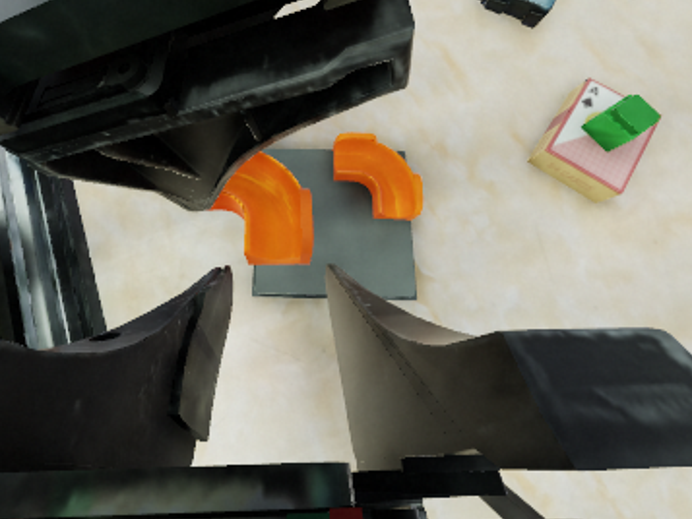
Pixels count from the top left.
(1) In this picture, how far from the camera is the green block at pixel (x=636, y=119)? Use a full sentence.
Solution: The image puts the green block at pixel (x=636, y=119) at a depth of 271 mm.
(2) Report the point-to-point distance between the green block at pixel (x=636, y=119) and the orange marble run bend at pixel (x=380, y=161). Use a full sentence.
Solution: distance from the green block at pixel (x=636, y=119) to the orange marble run bend at pixel (x=380, y=161) is roughly 192 mm
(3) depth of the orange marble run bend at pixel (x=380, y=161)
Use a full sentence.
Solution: The orange marble run bend at pixel (x=380, y=161) appears at a camera distance of 250 mm.
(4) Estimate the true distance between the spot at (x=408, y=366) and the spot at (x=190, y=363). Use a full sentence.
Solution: The direct distance between the spot at (x=408, y=366) and the spot at (x=190, y=363) works out to 64 mm.
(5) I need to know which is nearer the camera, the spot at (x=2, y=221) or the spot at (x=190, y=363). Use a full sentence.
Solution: Of the spot at (x=2, y=221) and the spot at (x=190, y=363), the one in front from the camera's view is the spot at (x=190, y=363).
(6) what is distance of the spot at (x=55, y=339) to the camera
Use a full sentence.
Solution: The distance from the camera to the spot at (x=55, y=339) is 193 mm.
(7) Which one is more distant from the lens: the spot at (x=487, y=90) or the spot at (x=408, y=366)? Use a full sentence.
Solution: Comparing how far the spot at (x=487, y=90) and the spot at (x=408, y=366) are from the camera, the farther is the spot at (x=487, y=90).
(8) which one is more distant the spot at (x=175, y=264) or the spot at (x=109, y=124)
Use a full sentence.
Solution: Between the spot at (x=175, y=264) and the spot at (x=109, y=124), the greater distance from the camera belongs to the spot at (x=175, y=264).
